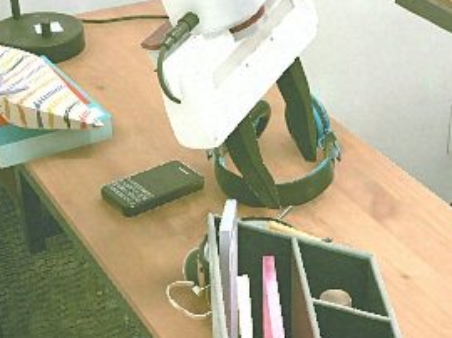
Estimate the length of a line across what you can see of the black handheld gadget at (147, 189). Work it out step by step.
True span: about 10.1 cm
Edges: (108, 204), (196, 172)
Apparent span = sqrt((196 - 108)^2 + (204 - 172)^2) = 94 px
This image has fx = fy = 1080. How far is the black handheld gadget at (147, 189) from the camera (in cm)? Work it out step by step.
Distance from the camera = focal length * true span / apparent span = 1080 * 10.1 / 94 = 116.0 cm
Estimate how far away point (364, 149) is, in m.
1.233
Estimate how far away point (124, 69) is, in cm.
140.5
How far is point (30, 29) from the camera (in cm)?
143.9
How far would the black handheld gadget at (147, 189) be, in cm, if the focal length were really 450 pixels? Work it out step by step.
Distance from the camera = focal length * true span / apparent span = 450 * 10.1 / 94 = 48.4 cm
